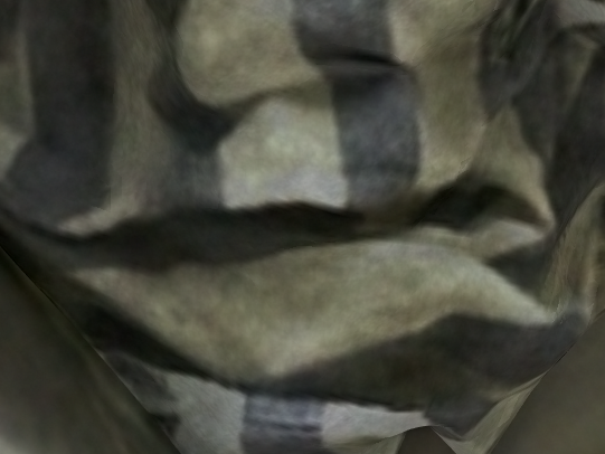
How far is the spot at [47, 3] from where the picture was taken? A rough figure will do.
27 cm
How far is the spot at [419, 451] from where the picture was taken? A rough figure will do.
34 cm
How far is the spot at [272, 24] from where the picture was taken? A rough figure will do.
24 cm
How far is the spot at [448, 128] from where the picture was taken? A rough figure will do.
25 cm
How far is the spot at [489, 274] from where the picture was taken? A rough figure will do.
27 cm
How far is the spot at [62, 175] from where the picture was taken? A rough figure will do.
28 cm
